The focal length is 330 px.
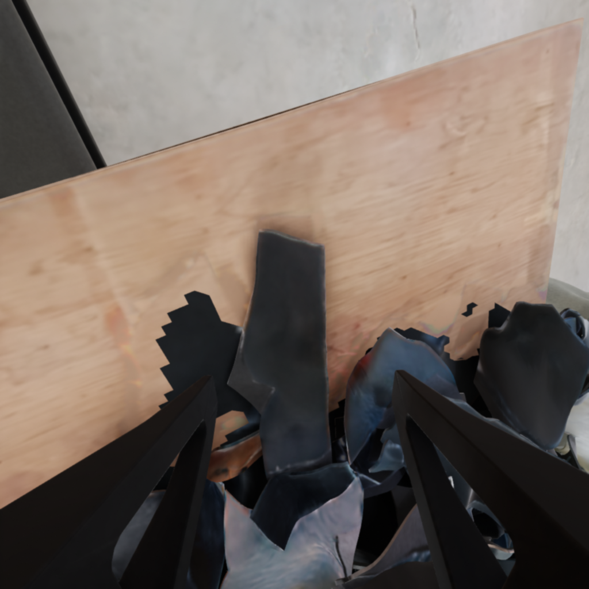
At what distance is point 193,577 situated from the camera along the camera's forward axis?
0.136 meters

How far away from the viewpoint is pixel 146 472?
0.218ft

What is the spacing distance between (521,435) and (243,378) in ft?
0.447

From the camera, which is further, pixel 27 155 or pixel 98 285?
pixel 27 155

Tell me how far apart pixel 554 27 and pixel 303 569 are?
0.244 m

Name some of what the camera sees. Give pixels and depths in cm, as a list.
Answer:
- oblong scrap (297, 342): 13.4 cm

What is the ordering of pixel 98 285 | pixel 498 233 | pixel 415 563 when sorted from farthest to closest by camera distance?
pixel 498 233, pixel 415 563, pixel 98 285

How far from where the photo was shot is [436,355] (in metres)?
0.150

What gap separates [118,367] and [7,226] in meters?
0.056

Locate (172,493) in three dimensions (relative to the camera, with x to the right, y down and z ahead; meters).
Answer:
(-0.034, 0.055, 0.092)

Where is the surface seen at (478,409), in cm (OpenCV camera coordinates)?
(10.2, 6.4, 18.3)

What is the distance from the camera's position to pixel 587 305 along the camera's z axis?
440 mm

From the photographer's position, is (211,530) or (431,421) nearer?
(431,421)

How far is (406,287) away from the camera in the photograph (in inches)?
6.14

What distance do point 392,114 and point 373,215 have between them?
0.119 feet

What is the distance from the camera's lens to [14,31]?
1.428 feet

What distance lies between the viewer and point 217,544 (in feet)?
0.465

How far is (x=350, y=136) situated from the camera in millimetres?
117
